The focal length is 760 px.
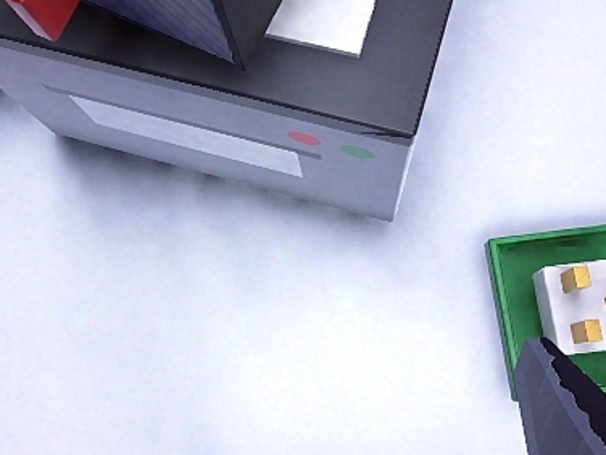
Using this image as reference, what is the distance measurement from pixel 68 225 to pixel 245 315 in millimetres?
73

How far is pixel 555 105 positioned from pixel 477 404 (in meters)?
0.105

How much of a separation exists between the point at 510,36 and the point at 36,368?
0.671 ft

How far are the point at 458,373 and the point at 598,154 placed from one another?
0.088 m

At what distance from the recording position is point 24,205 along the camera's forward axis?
274 mm

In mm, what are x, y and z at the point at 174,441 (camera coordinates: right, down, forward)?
(-43, 72, 254)

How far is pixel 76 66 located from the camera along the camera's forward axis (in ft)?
0.617

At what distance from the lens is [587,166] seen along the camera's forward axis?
26.4 centimetres

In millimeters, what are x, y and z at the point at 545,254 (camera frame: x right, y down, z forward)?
(79, 9, 255)

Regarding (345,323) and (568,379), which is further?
(345,323)

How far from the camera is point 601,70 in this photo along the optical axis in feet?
0.886

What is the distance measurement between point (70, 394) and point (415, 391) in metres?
0.117

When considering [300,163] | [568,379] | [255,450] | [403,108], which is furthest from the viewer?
[255,450]

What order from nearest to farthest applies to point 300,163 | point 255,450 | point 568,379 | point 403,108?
point 568,379, point 403,108, point 300,163, point 255,450

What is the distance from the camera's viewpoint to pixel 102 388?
25.9 cm

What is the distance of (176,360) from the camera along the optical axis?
259 mm

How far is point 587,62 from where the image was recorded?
271mm

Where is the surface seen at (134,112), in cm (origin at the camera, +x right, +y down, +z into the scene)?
(-4.9, -3.3, 21.5)

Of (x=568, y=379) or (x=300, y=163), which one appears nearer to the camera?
(x=568, y=379)

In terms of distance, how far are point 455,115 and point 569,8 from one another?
56 mm

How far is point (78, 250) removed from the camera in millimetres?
269

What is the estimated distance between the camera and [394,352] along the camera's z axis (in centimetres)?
25.5

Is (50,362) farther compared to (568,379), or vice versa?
(50,362)
